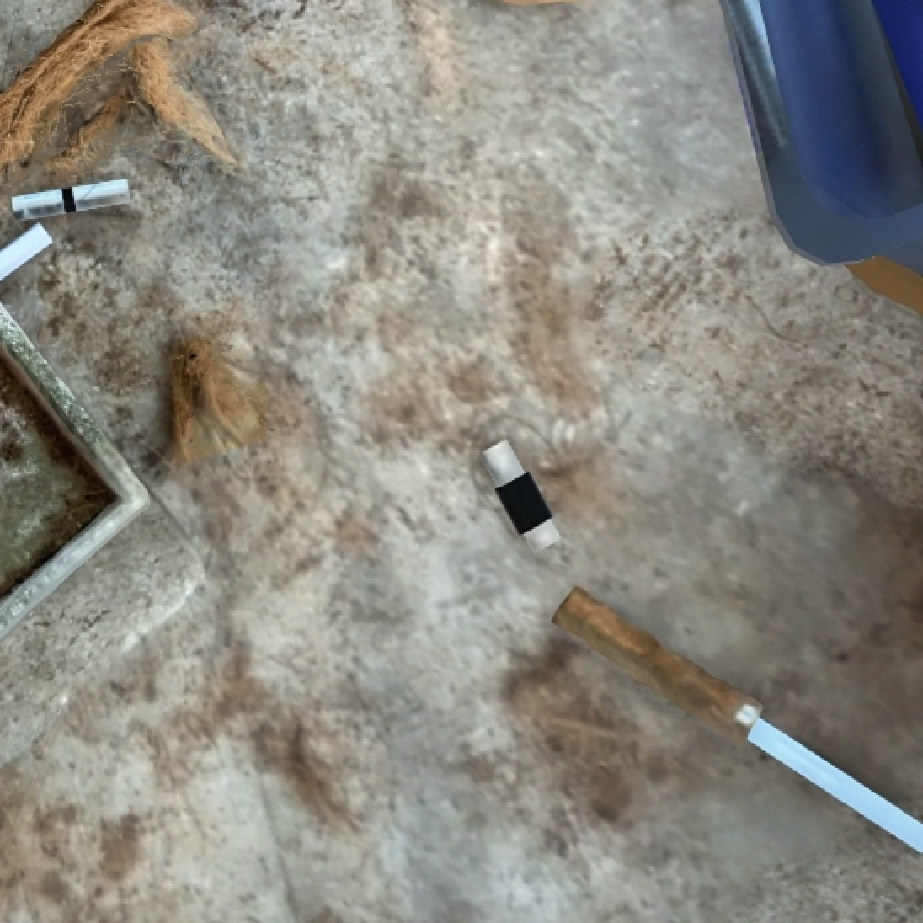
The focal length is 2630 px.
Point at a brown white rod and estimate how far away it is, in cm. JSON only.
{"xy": [615, 632], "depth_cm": 200.6}
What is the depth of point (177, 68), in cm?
203.6
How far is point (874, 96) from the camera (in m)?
2.01
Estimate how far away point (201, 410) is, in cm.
202.6
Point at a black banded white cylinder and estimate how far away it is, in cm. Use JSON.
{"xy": [526, 522], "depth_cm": 201.9}
